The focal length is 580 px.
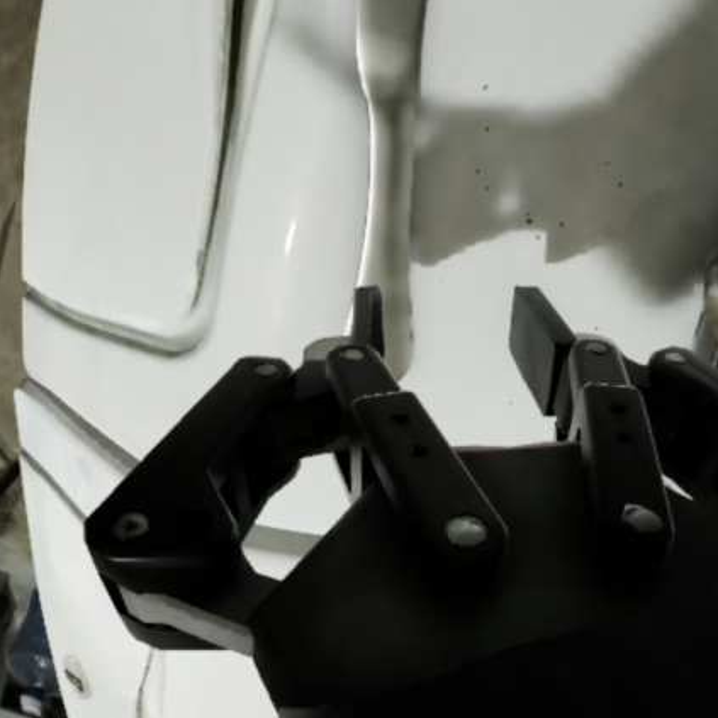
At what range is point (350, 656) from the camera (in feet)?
0.212

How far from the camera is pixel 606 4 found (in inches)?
6.11

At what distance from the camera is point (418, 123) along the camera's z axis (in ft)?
0.580

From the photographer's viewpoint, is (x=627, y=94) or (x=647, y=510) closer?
(x=647, y=510)

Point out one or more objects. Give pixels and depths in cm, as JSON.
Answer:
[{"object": "white appliance", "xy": [99, 202], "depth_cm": 23.0}]

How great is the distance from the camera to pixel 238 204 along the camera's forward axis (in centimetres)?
19.6

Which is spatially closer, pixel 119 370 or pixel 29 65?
pixel 119 370

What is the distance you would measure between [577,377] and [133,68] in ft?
0.645

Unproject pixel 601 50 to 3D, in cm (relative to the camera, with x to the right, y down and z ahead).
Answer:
(8.2, -10.2, 16.4)

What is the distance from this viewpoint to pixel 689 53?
0.534 ft

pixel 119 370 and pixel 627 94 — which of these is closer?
pixel 627 94

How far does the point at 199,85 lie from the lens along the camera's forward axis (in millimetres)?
187

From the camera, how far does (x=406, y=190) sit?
18.5 centimetres

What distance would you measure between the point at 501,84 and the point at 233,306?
4.91 inches

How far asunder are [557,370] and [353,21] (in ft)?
0.397

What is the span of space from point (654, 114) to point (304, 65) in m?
0.123

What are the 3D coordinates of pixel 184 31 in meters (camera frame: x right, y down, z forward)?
(-0.065, -0.117, 0.182)

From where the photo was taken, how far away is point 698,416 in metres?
0.119
